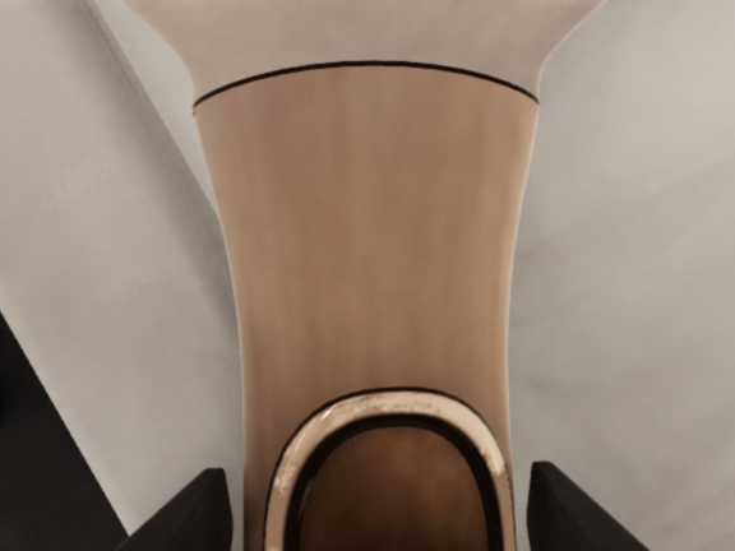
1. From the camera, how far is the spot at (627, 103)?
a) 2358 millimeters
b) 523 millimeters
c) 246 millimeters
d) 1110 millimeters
c)
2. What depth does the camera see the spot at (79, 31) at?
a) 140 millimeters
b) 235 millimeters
a)
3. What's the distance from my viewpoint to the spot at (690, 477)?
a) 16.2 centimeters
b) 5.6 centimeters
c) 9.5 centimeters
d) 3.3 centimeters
a)
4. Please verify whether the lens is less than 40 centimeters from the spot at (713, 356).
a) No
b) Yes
b)
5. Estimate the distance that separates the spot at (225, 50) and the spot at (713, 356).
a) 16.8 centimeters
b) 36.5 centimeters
a)
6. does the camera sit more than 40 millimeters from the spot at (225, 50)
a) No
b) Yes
b)
